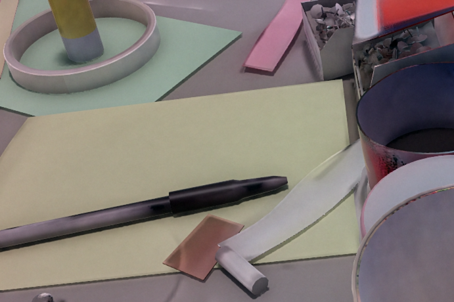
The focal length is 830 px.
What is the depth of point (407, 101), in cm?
36.8
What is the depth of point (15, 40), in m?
0.478
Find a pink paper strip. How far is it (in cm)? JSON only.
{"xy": [271, 54], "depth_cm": 45.5}
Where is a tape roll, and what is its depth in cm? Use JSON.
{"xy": [110, 75], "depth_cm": 45.0}
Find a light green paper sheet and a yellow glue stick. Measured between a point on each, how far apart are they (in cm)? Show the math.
Light green paper sheet: at (175, 62), depth ≈ 46.3 cm
Yellow glue stick: at (74, 36), depth ≈ 46.1 cm
Gap in the image plane ≈ 5.7 cm
Depth gap = 46.3 − 46.1 = 0.2 cm
Distance = √(gap in the image plane² + depth gap²) = √(5.7² + 0.2²) = 5.7 cm
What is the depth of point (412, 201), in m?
0.237
